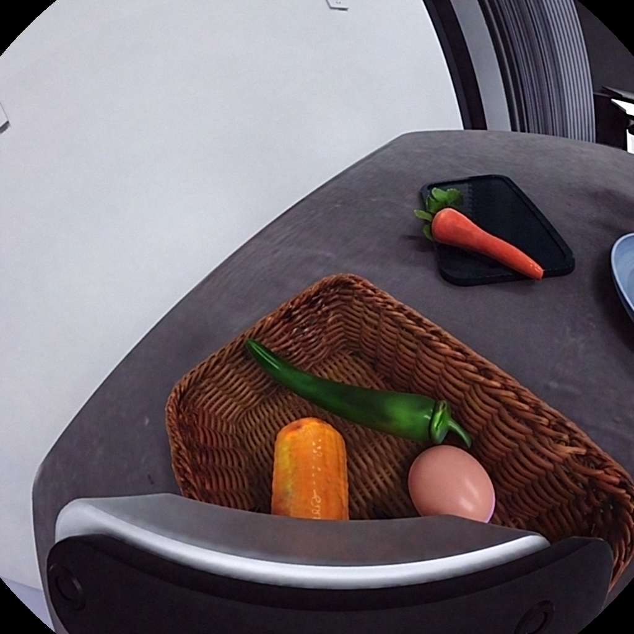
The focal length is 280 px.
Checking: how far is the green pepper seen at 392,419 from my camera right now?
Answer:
155 millimeters
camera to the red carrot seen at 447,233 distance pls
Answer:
270 millimeters
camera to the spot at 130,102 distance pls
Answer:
297 millimeters
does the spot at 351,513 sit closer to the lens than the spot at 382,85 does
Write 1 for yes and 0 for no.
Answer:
1
